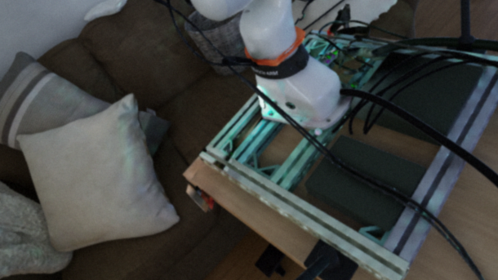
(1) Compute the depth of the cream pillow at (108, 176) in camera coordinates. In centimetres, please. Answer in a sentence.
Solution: From the lens, the cream pillow at (108, 176) is about 93.7 cm away.
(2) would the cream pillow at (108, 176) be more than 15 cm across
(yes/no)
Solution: yes
